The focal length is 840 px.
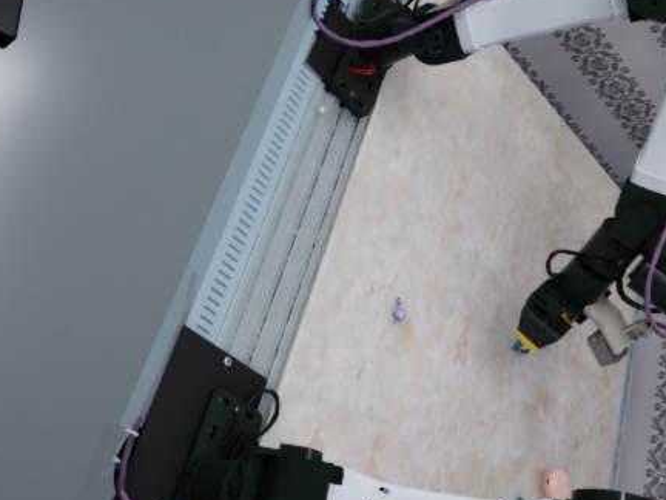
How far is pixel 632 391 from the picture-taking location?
59.24 inches

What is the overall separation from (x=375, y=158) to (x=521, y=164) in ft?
1.160

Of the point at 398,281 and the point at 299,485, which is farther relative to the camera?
the point at 398,281

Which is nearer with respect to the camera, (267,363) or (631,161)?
(267,363)

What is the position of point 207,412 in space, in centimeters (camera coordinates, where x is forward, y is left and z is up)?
(82.4, 12.5, -16.2)

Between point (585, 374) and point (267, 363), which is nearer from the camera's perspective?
point (267, 363)

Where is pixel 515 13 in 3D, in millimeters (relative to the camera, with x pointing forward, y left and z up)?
(965, -200, 260)

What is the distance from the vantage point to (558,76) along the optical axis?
4.944 ft

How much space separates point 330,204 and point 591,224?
0.643 meters

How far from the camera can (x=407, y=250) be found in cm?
112.0

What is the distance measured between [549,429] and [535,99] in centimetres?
53.9

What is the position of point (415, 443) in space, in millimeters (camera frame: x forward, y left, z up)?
(1062, -104, -246)

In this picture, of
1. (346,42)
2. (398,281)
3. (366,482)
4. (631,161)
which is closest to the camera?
(366,482)

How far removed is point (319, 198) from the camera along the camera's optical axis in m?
1.018

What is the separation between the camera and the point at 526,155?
1379 mm

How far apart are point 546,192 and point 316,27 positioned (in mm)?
527

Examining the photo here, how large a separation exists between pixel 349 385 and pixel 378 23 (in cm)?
44.8

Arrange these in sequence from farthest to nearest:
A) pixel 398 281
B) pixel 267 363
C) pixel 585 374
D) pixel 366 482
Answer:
pixel 585 374
pixel 398 281
pixel 267 363
pixel 366 482

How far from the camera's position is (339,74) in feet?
3.473

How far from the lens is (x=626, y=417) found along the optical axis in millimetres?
1482

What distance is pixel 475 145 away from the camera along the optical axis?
1279 mm

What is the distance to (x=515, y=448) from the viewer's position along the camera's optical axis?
1216 mm

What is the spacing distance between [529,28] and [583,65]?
55.2 centimetres
